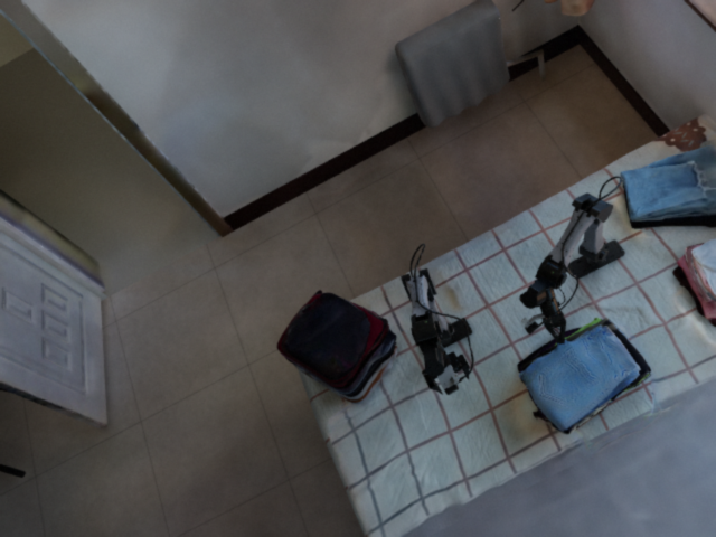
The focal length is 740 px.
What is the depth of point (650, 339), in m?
2.533
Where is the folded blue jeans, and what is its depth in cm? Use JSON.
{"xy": [577, 363], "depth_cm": 239.2}
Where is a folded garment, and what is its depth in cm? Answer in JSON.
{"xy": [377, 352], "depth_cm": 261.2}
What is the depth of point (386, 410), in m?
2.699
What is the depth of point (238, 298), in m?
3.712
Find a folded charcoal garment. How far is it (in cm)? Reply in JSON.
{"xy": [322, 346], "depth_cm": 252.9}
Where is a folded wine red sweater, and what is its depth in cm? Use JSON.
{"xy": [376, 332], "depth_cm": 254.0}
